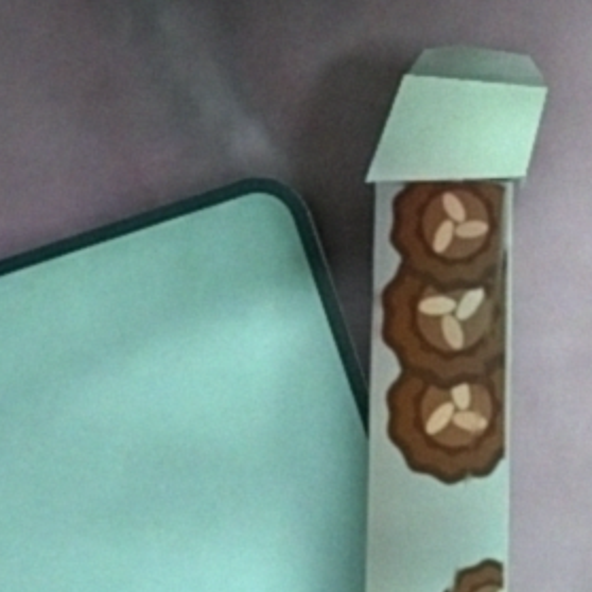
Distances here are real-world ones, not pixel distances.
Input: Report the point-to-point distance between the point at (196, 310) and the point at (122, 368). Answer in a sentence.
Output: It's about 29mm.
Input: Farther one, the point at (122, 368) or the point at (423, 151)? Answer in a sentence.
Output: The point at (122, 368) is the farther one.
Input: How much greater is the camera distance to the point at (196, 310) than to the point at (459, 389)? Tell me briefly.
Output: Around 48mm deeper.
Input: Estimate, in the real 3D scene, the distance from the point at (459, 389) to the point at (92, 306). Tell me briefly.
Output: About 116mm apart.
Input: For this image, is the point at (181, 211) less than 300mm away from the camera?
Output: yes
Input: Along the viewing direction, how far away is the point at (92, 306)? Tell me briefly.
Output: Around 228mm.
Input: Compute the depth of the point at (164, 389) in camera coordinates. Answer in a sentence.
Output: The camera is 226mm from the point at (164, 389).
